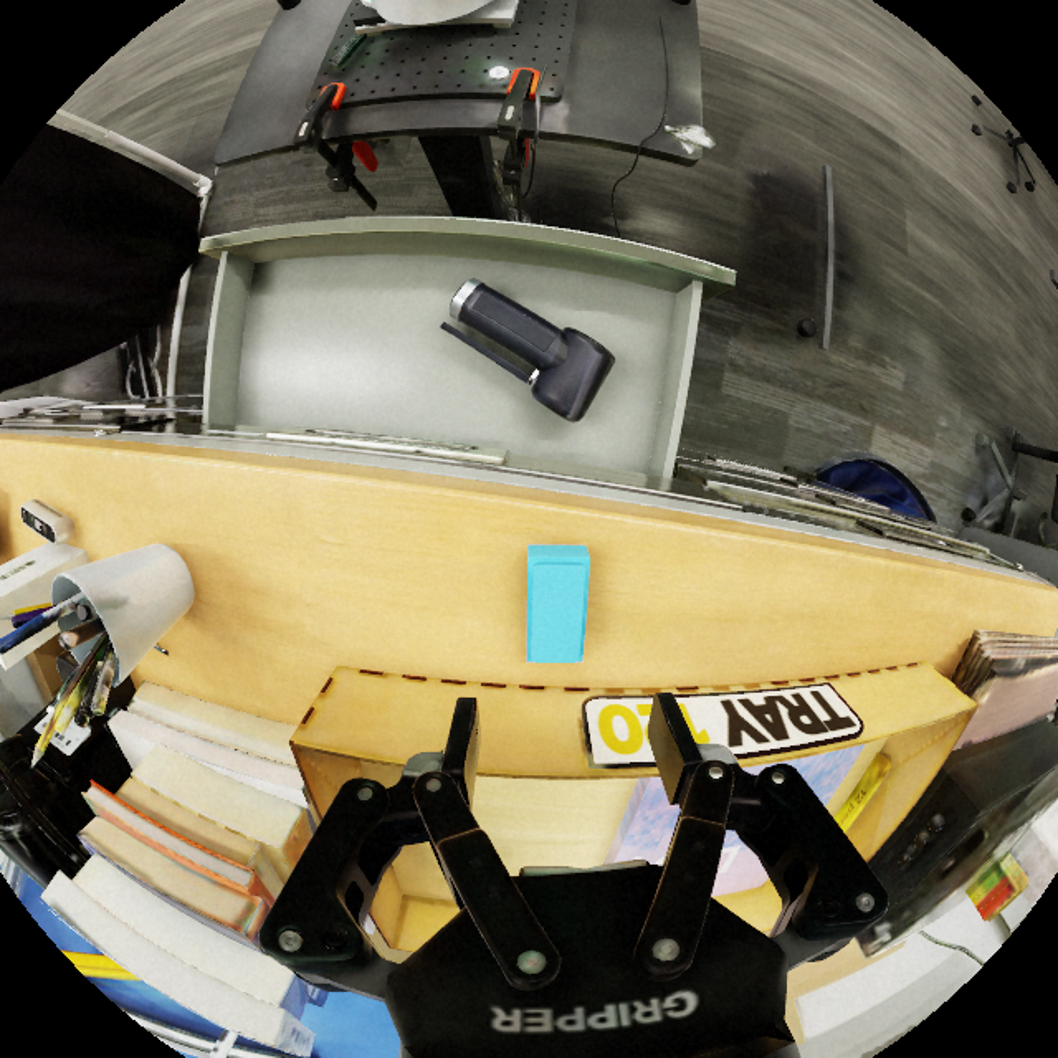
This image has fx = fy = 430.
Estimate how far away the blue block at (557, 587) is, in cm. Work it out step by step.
Actual size ≈ 6.4 cm
Opposite edges: (557, 662), (558, 545)
Size in pixels = √((558 - 557)² + (662 - 545)²) = 117 px
Depth = focal length · actual size / size in pixels = 430 · 6.4 / 117 = 23.5 cm
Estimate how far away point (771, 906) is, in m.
0.323
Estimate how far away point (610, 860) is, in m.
0.308
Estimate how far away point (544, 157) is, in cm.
91.6
